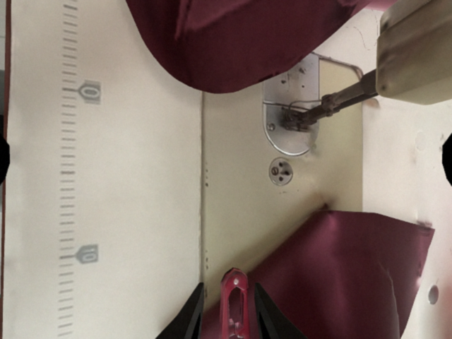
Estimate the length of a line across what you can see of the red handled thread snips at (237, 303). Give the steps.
Physical size ≈ 2.0 cm
Opposite edges: (220, 303), (247, 303)
Size in the image = 247 - 220 = 27 px
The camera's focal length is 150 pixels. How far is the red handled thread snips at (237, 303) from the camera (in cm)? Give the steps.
Depth = focal length * physical size / size in the image = 150 * 2.0 / 27 = 11.1 cm
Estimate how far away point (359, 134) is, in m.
0.170
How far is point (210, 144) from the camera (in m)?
0.118
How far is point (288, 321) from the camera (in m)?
0.070
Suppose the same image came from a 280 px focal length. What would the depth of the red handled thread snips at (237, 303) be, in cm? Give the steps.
Depth = focal length * physical size / size in the image = 280 * 2.0 / 27 = 20.7 cm
